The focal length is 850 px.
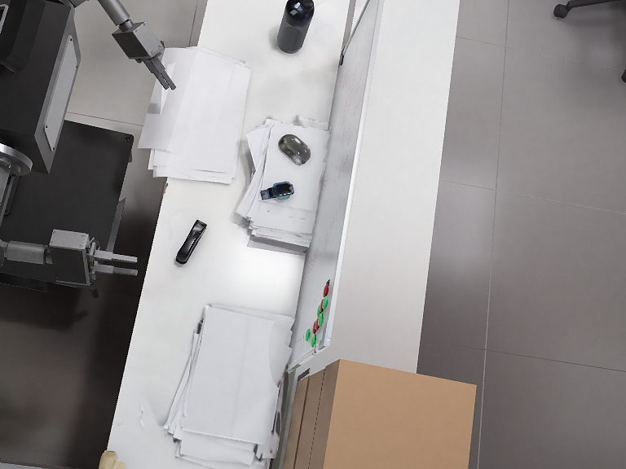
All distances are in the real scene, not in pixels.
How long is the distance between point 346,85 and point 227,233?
490 mm

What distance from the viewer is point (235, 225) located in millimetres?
2229

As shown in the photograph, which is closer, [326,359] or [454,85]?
[326,359]

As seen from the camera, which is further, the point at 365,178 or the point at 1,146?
the point at 365,178

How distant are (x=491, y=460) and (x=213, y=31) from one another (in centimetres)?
169.0

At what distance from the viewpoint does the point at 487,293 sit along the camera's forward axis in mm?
3047

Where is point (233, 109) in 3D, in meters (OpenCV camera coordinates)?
(-0.216, -0.340, 2.307)

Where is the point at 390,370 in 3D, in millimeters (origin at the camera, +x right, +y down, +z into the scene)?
(151, 266, 1661)

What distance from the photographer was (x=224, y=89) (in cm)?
231.4

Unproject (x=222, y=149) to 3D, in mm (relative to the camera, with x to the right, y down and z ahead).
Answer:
(-243, -228, 2271)

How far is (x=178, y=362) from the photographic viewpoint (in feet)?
6.925

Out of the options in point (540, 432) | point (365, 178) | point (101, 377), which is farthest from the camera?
point (540, 432)

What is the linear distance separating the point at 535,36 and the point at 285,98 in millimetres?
1459

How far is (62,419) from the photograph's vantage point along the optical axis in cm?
268.4

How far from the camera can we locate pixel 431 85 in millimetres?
2437

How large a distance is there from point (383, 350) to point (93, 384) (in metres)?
1.045

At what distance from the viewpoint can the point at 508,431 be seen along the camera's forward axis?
9.606 feet

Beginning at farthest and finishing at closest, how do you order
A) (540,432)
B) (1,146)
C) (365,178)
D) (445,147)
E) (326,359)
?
(445,147), (540,432), (365,178), (326,359), (1,146)

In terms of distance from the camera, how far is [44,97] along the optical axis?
1.649m

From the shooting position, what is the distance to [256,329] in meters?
2.144

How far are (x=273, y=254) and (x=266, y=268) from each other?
0.041 metres

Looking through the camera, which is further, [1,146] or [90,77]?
[90,77]

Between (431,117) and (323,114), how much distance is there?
1.029 ft
